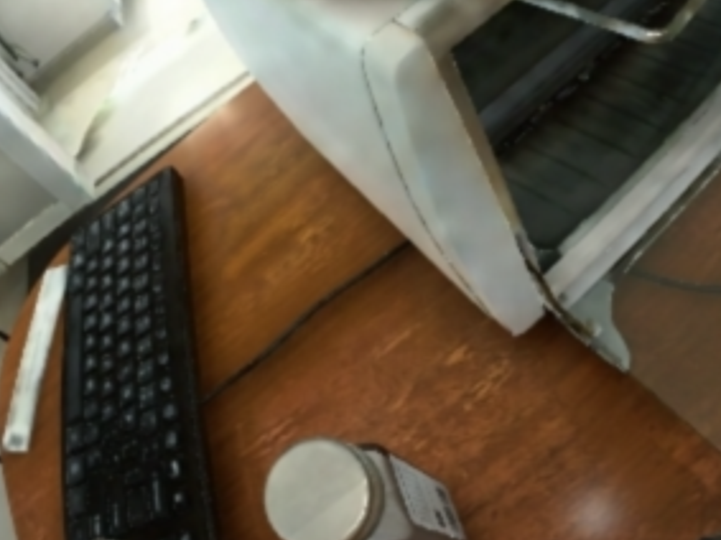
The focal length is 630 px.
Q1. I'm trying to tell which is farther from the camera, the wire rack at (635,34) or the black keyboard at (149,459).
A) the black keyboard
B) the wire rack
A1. A

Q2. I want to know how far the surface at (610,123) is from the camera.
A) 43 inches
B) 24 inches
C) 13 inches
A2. C

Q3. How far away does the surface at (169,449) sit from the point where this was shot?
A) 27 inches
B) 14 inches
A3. B

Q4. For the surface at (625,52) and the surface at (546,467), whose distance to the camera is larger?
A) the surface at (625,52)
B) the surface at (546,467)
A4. A

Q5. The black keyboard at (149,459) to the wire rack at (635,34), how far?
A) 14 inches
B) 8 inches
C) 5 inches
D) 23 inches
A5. A

